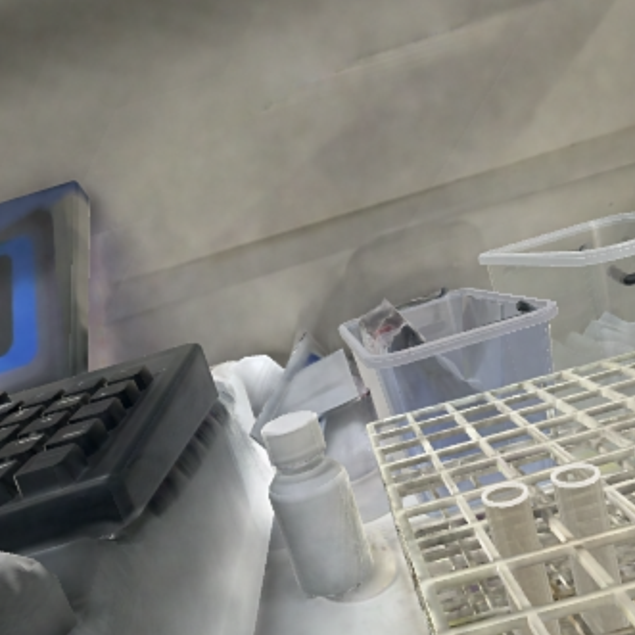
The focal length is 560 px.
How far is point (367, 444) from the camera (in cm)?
38.0
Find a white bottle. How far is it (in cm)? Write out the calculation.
Pixel: (298, 495)
Edges: (300, 464), (343, 592)
Size in pixels = sqrt((343 - 300)^2 + (592 - 464)^2) = 135 px
Actual size ≈ 6.4 cm
Depth = focal length * actual size / size in pixels = 560 * 6.4 / 135 = 26.5 cm
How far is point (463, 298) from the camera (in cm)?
40.9
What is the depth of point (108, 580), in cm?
14.4
